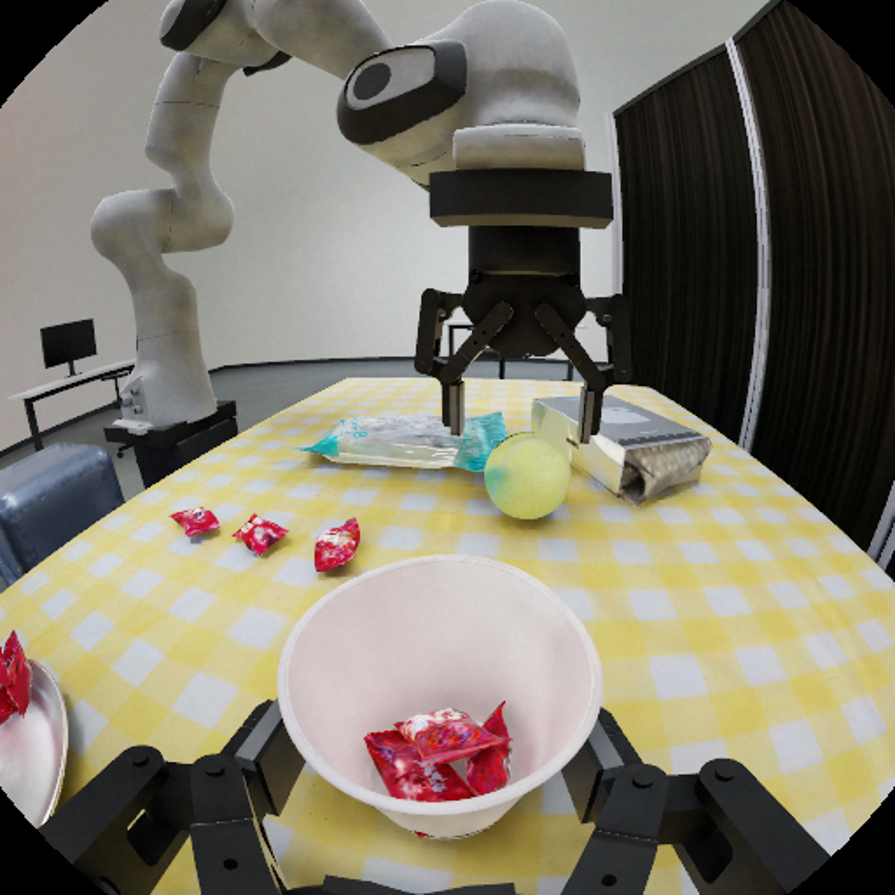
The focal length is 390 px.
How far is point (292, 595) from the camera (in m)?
0.208
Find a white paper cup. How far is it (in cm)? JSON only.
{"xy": [525, 637], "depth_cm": 10.7}
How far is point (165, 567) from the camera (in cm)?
21.9
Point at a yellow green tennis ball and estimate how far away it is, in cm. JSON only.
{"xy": [532, 474], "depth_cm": 25.7}
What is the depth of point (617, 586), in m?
0.211
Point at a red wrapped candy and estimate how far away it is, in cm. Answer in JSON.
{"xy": [427, 731], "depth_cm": 10.3}
